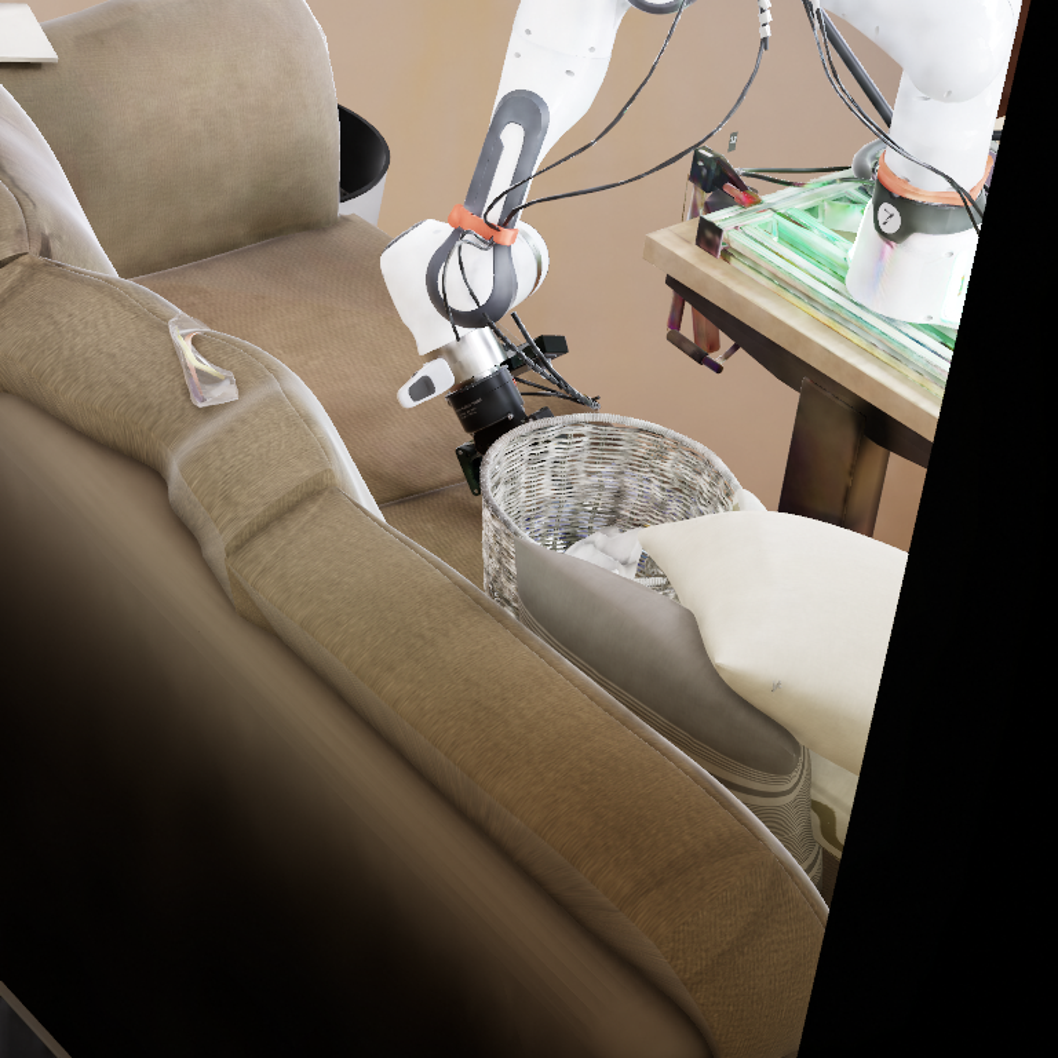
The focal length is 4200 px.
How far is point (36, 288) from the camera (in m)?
4.257
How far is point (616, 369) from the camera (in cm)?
600.1
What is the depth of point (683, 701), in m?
3.731
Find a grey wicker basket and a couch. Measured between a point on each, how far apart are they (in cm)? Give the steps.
Grey wicker basket: pixel (504, 524), depth: about 423.1 cm
Couch: pixel (473, 670), depth: about 373.2 cm
Offset across the image: about 13.3 cm
Depth offset = 423.1 - 373.2 = 49.9 cm
Straight-line distance = sqrt(offset across the image^2 + depth offset^2) = sqrt(13.3^2 + 49.9^2) = 51.6 cm
